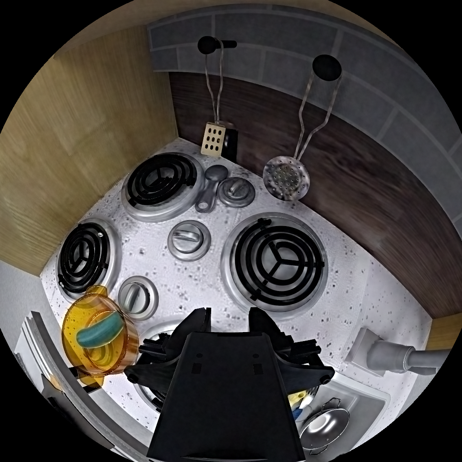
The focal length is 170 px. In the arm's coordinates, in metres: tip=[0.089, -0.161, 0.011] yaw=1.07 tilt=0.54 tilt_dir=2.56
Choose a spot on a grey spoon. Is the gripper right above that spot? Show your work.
Grey spoon: at (208, 192)
Where the gripper would land: (227, 315)
Error right in the image ≈ -0.027 m
Error up in the image ≈ 0.158 m
Image right, in the arm's axes = (cos(yaw), sin(yaw)) = (cos(1.07), sin(1.07)) = (0.480, 0.877)
Image up, in the arm's axes = (-sin(yaw), cos(yaw)) = (-0.877, 0.480)
Move = error right × image right + error up × image up = -0.027 × (0.480, 0.877) + 0.158 × (-0.877, 0.480) = (-0.152, 0.052) m
Target = tip + move = (0.089, -0.161) + (-0.152, 0.052) = (-0.063, -0.109) m
Length of the move = √((-0.152)² + 0.052²) = 0.161 m
Lined up (within 0.02 m)? 0.161 ≥ 0.02, so no
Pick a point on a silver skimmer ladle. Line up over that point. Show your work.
Silver skimmer ladle: at (300, 186)
Where the gripper would land: (227, 315)
Error right in the image ≈ 0.067 m
Error up in the image ≈ 0.113 m
Image right, in the arm's axes = (cos(yaw), sin(yaw)) = (cos(1.07), sin(1.07)) = (0.480, 0.877)
Image up, in the arm's axes = (-sin(yaw), cos(yaw)) = (-0.877, 0.480)
Move = error right × image right + error up × image up = 0.067 × (0.480, 0.877) + 0.113 × (-0.877, 0.480) = (-0.067, 0.113) m
Target = tip + move = (0.089, -0.161) + (-0.067, 0.113) = (0.022, -0.048) m
Length of the move = √((-0.067)² + 0.113²) = 0.131 m
Lined up before the move (within 0.02 m)? 0.131 ≥ 0.02, so no
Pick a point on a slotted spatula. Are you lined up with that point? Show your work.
Slotted spatula: at (215, 153)
Where the gripper would land: (227, 315)
Error right in the image ≈ -0.016 m
Error up in the image ≈ 0.167 m
Image right, in the arm's axes = (cos(yaw), sin(yaw)) = (cos(1.07), sin(1.07)) = (0.480, 0.877)
Image up, in the arm's axes = (-sin(yaw), cos(yaw)) = (-0.877, 0.480)
Move = error right × image right + error up × image up = -0.016 × (0.480, 0.877) + 0.167 × (-0.877, 0.480) = (-0.154, 0.066) m
Target = tip + move = (0.089, -0.161) + (-0.154, 0.066) = (-0.065, -0.095) m
Length of the move = √((-0.154)² + 0.066²) = 0.168 m
Lined up (within 0.02 m)? 0.168 ≥ 0.02, so no
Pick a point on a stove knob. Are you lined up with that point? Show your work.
Stove knob: at (240, 187)
Where the gripper would land: (227, 315)
Error right in the image ≈ 0.017 m
Error up in the image ≈ 0.161 m
Image right, in the arm's axes = (cos(yaw), sin(yaw)) = (cos(1.07), sin(1.07)) = (0.480, 0.877)
Image up, in the arm's axes = (-sin(yaw), cos(yaw)) = (-0.877, 0.480)
Move = error right × image right + error up × image up = 0.017 × (0.480, 0.877) + 0.161 × (-0.877, 0.480) = (-0.133, 0.092) m
Target = tip + move = (0.089, -0.161) + (-0.133, 0.092) = (-0.044, -0.069) m
Length of the move = √((-0.133)² + 0.092²) = 0.162 m
Lined up (within 0.02 m)? 0.162 ≥ 0.02, so no
